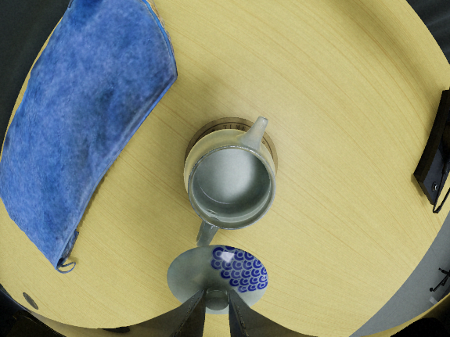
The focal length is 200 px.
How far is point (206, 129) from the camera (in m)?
0.200
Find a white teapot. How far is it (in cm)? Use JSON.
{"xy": [232, 181], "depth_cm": 20.0}
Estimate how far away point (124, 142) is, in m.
0.200
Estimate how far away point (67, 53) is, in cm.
16.0
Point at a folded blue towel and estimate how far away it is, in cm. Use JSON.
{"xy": [73, 140], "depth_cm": 18.4}
